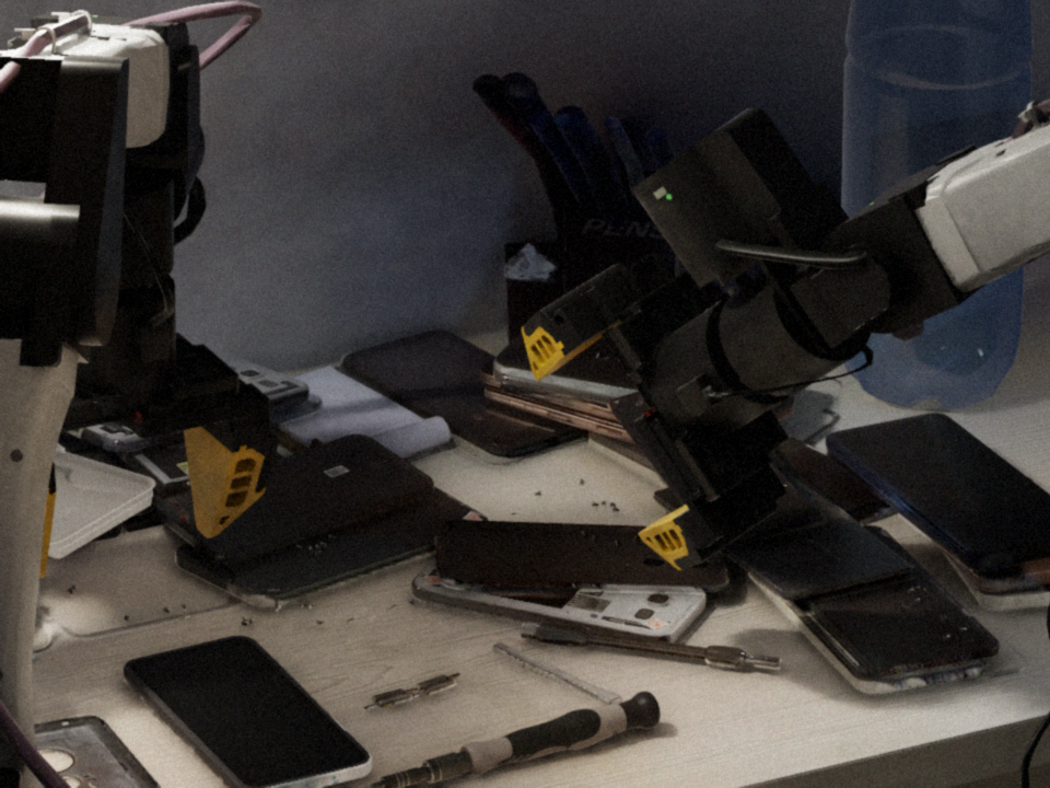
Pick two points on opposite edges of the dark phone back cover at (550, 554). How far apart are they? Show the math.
True span ≈ 15.1 cm
Opposite edges: (435, 551), (726, 560)
Span in pixels = √((726 - 435)² + (560 - 551)²) = 291 px
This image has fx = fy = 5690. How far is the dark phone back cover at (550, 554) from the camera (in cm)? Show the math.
Distance from the camera = focal length · true span / span in pixels = 5690 · 15.1 / 291 = 295.3 cm
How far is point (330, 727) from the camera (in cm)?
278.2
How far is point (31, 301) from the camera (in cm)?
243.6
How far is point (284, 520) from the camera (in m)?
2.976
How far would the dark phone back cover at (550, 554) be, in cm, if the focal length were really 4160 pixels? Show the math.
Distance from the camera = focal length · true span / span in pixels = 4160 · 15.1 / 291 = 215.9 cm
